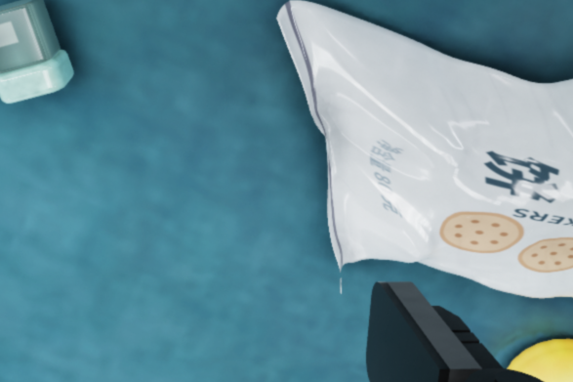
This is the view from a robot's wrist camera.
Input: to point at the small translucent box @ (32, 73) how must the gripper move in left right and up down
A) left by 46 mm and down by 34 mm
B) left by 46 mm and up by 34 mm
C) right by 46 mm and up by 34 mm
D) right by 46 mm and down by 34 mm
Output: B)
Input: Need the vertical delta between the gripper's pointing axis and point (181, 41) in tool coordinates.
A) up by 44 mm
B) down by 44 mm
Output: A)
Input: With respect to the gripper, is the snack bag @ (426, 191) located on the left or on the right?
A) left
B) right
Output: B)
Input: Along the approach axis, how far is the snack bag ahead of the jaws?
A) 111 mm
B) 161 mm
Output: A)
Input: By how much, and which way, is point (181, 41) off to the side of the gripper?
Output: right by 7 mm
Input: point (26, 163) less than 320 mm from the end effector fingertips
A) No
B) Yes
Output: B)
